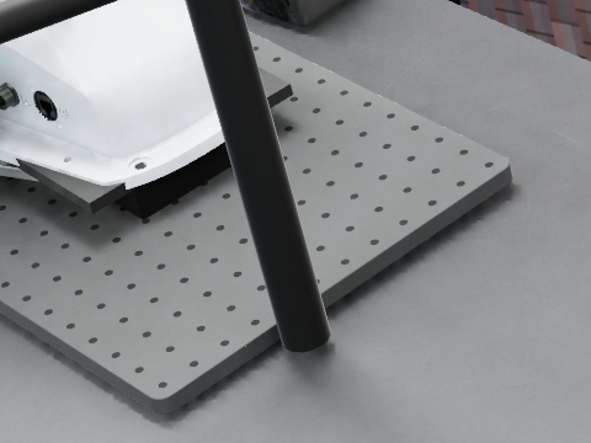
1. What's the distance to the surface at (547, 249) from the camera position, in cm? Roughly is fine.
223 centimeters.
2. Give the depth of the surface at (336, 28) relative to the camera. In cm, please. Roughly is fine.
251 centimeters.
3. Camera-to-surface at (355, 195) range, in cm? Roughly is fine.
230 centimeters.
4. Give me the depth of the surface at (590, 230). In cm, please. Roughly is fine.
224 centimeters.
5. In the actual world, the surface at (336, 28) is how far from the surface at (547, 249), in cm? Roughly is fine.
35 centimeters.
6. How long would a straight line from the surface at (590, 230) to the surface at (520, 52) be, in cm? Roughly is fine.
23 centimeters.
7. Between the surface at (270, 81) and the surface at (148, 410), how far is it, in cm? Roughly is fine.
30 centimeters.
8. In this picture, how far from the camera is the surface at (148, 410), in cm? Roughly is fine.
218 centimeters.
